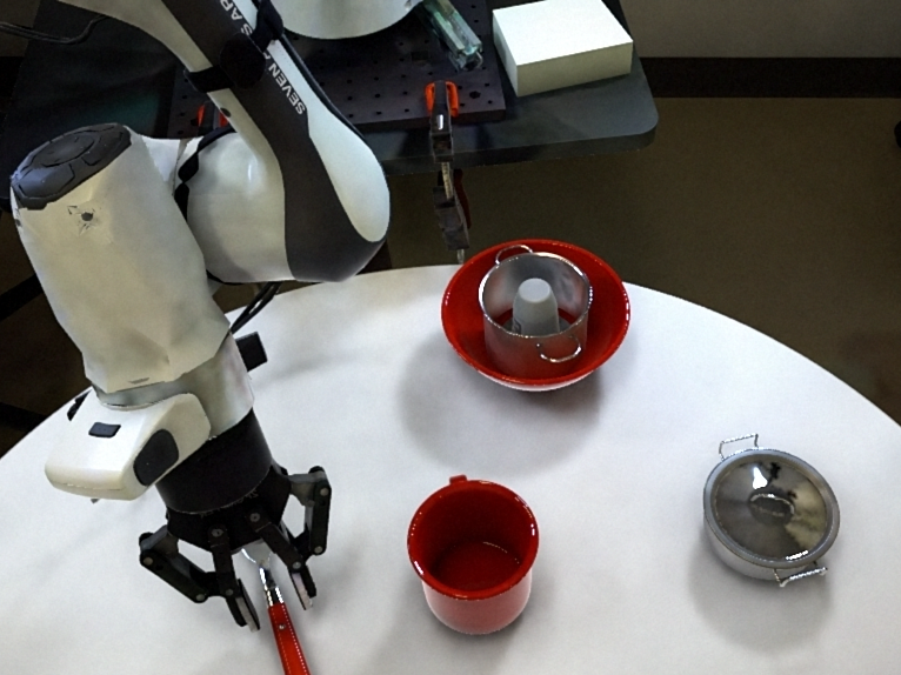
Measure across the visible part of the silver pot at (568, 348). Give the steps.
Physical size: about 8.9 cm
Opposite edges: (481, 306), (586, 320)
Size in the image = sqrt((586 - 481)^2 + (320 - 306)^2) = 106 px
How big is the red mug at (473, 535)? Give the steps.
Physical size: about 11.1 cm
Opposite edges: (456, 630), (484, 481)
Size in the image = sqrt((484 - 456)^2 + (630 - 481)^2) = 152 px
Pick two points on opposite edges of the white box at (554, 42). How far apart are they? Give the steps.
Physical size: about 11.7 cm
Opposite edges: (500, 54), (623, 28)
Size in the image = sqrt((623 - 500)^2 + (54 - 28)^2) = 126 px
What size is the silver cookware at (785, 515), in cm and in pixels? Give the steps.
Physical size: about 10.2 cm
Opposite edges: (708, 477), (835, 540)
Size in the image = sqrt((835 - 708)^2 + (540 - 477)^2) = 142 px
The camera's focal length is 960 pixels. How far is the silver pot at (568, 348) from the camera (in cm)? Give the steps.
Depth = focal length * physical size / size in the image = 960 * 8.9 / 106 = 80.6 cm
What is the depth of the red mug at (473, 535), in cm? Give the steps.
Depth = focal length * physical size / size in the image = 960 * 11.1 / 152 = 70.1 cm
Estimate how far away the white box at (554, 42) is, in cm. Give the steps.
Depth = focal length * physical size / size in the image = 960 * 11.7 / 126 = 89.1 cm
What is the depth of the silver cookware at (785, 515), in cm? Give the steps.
Depth = focal length * physical size / size in the image = 960 * 10.2 / 142 = 69.0 cm
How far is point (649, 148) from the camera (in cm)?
211.4
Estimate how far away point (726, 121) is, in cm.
216.3
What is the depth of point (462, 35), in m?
0.900
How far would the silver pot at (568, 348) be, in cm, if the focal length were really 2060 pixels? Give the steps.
Depth = focal length * physical size / size in the image = 2060 * 8.9 / 106 = 173.0 cm
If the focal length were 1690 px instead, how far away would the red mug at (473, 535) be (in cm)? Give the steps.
Depth = focal length * physical size / size in the image = 1690 * 11.1 / 152 = 123.4 cm
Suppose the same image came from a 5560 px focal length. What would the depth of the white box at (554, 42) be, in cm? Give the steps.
Depth = focal length * physical size / size in the image = 5560 * 11.7 / 126 = 516.3 cm
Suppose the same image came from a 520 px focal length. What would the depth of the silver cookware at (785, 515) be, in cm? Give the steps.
Depth = focal length * physical size / size in the image = 520 * 10.2 / 142 = 37.4 cm
